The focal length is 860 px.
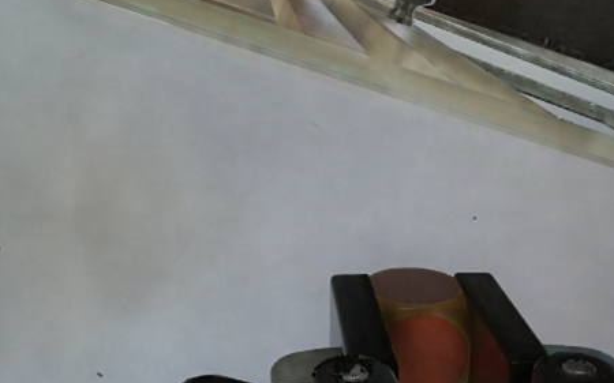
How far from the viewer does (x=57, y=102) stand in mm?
212

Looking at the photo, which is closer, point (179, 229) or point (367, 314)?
point (367, 314)

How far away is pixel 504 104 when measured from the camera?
27.2cm

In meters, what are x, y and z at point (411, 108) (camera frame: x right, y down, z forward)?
(0.026, -0.021, 0.219)

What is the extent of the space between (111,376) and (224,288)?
0.134 feet

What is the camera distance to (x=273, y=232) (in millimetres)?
227

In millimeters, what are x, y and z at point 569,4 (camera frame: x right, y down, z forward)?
(393, -281, 1301)

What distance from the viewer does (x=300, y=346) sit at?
0.24m

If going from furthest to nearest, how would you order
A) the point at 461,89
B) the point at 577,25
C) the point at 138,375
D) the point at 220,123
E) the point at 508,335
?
the point at 577,25
the point at 461,89
the point at 138,375
the point at 220,123
the point at 508,335

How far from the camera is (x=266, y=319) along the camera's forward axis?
234mm

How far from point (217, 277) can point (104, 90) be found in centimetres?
5.8

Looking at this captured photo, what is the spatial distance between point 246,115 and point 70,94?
0.04 metres

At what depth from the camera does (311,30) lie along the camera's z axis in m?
0.58

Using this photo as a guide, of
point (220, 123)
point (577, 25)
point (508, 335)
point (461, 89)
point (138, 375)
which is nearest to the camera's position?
point (508, 335)

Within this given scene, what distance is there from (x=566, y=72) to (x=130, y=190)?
1007mm

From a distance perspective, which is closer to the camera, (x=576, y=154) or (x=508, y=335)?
(x=508, y=335)

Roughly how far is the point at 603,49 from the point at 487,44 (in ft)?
0.99

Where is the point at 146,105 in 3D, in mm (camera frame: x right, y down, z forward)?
(-40, -22, 214)

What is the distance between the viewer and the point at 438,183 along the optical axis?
0.740 ft

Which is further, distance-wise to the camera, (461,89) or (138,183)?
(461,89)

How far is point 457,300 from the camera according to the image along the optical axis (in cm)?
15.7

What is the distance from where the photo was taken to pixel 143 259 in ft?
0.74

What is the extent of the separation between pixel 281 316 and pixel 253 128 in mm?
53
